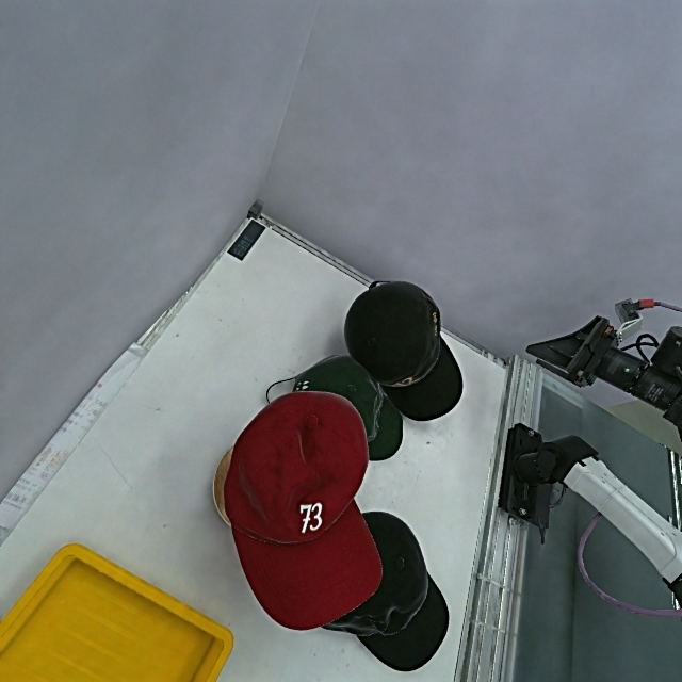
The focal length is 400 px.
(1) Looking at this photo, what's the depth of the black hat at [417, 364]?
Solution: ~66.2 cm.
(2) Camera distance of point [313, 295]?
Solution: ~84.5 cm.
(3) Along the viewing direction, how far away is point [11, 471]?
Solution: ~50.4 cm.
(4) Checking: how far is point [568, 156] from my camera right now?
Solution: ~60.4 cm.
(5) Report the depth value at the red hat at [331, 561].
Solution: ~44.7 cm.
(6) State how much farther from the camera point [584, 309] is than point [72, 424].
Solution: ~22.6 cm.
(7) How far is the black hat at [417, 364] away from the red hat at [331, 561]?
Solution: ~32.9 cm.
